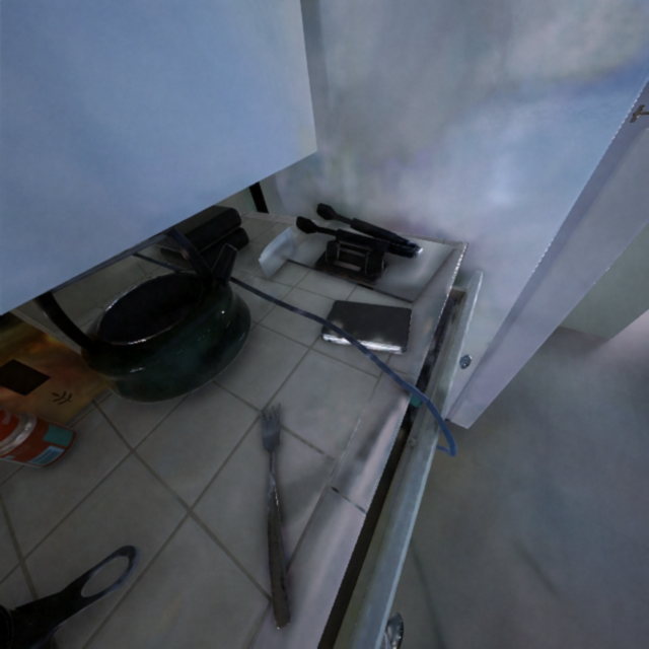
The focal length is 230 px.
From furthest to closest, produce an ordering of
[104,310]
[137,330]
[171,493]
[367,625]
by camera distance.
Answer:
[137,330] → [104,310] → [171,493] → [367,625]

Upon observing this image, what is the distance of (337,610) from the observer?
0.241m

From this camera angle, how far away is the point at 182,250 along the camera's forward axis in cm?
30.5

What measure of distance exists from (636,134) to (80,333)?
2.351ft

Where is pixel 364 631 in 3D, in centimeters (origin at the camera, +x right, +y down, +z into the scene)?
(3.4, 26.3, 19.8)

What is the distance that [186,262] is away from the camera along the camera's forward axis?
1.653 ft

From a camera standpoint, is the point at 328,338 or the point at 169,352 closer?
the point at 169,352

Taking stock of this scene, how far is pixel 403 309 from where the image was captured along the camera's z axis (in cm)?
36.1

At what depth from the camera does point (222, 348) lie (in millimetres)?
301

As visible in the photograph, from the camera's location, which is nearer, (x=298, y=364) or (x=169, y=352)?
(x=169, y=352)

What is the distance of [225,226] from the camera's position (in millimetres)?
513

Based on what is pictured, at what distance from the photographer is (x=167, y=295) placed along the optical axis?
40.8 cm

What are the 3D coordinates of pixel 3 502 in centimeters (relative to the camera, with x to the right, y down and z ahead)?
(-35.9, 19.9, 25.9)

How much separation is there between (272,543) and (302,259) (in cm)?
44.9

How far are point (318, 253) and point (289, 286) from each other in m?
0.115

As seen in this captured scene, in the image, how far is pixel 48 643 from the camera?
0.180 meters

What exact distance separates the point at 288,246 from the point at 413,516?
18.97 inches
